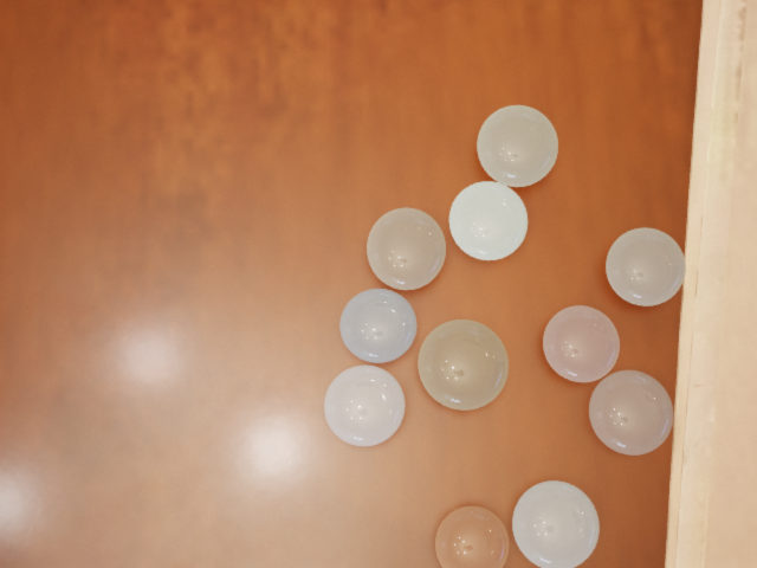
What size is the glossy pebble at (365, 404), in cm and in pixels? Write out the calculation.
Real span: about 1.9 cm
Opposite edges: (336, 434), (393, 377)
Span in the image = sqrt((393 - 336)^2 + (434 - 377)^2) = 81 px
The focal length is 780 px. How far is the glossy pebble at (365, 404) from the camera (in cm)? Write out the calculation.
Depth = focal length * real span / span in the image = 780 * 1.9 / 81 = 18.3 cm
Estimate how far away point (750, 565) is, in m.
0.178
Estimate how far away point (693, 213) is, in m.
0.194
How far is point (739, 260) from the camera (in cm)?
19.2
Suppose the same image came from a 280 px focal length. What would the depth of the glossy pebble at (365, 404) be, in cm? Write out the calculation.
Depth = focal length * real span / span in the image = 280 * 1.9 / 81 = 6.6 cm
